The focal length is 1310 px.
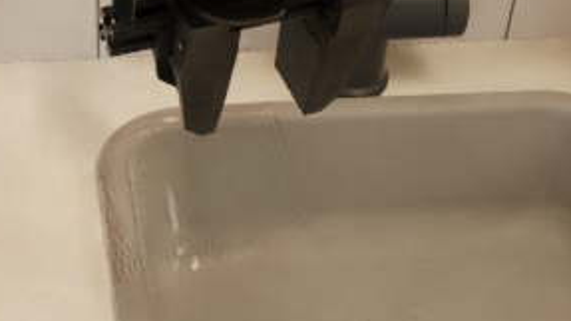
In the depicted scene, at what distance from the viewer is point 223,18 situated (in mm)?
344

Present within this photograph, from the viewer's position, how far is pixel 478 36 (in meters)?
0.638

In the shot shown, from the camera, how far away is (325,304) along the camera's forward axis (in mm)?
573

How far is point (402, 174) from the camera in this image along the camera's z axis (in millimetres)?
596

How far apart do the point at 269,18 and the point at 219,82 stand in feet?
0.103

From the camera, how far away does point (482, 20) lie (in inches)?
24.90

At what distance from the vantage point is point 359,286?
0.584 metres

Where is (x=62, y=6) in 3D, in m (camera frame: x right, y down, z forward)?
(-0.099, -0.068, 0.579)

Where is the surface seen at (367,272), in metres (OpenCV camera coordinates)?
(0.036, 0.050, 0.591)

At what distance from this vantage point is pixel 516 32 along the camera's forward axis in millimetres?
641

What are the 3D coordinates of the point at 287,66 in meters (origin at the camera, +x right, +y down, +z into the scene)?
(0.001, -0.029, 0.403)

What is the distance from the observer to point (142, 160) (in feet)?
1.812

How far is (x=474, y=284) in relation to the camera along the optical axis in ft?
1.940

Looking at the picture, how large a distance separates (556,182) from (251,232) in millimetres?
143

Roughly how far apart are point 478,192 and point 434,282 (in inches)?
1.94
